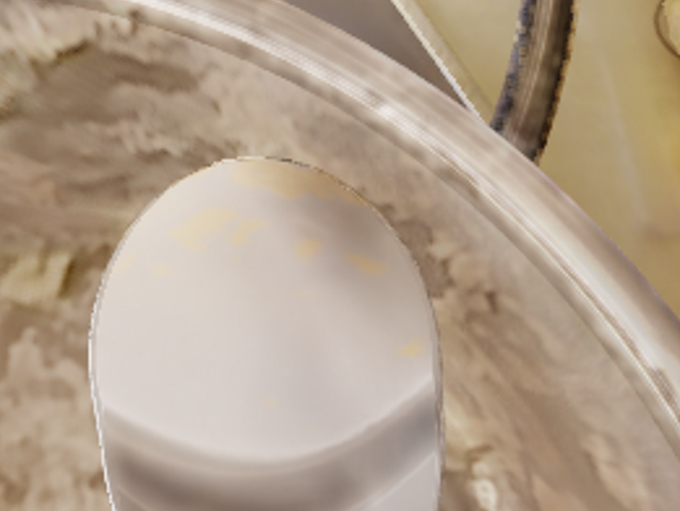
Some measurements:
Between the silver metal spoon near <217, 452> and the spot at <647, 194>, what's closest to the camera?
The silver metal spoon near <217, 452>, it seems.
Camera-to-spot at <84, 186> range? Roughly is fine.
Estimated at 7 inches.
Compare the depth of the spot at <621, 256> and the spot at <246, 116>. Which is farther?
The spot at <246, 116> is the farther one.
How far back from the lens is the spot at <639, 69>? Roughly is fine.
10 inches from the camera.
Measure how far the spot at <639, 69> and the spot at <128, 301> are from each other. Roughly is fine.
approx 8 inches
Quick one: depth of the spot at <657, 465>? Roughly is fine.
Looks like 4 inches.
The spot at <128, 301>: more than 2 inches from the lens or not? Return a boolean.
true
